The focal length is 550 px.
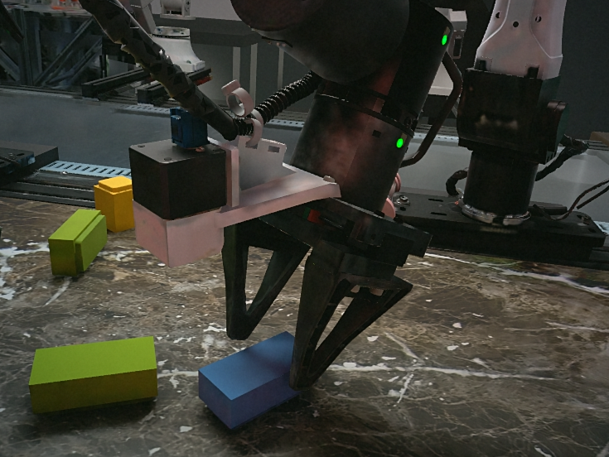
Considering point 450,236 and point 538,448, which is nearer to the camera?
point 538,448

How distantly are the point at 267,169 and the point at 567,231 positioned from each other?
37.6 cm

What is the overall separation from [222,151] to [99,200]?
328mm

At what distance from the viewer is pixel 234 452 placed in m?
0.280

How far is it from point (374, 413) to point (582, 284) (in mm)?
269

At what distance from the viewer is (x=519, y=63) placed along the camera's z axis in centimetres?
45.5

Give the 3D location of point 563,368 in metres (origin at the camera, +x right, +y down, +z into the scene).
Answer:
(0.172, 0.093, 0.366)

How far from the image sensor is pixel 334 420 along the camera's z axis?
1.003ft

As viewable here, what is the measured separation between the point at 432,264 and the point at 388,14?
30.4 cm

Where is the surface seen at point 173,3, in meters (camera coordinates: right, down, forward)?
(-0.298, -0.512, 1.250)

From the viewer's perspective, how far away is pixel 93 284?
423mm

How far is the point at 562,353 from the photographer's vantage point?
1.252ft

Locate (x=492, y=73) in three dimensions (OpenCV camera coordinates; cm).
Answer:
(15.9, -13.2, 46.7)

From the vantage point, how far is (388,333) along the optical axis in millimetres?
389

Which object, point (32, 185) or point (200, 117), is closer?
point (200, 117)

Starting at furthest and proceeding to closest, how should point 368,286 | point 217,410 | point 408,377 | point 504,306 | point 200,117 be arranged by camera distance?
point 504,306 > point 408,377 > point 217,410 > point 368,286 > point 200,117

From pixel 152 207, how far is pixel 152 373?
0.118 metres

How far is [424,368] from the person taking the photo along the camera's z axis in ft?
1.163

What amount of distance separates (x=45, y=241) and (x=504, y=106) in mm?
415

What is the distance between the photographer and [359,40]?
227 mm

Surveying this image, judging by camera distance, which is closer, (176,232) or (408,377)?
(176,232)

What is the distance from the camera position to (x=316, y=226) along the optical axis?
26.1cm

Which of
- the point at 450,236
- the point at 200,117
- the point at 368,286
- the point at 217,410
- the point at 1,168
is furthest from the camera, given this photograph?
the point at 1,168
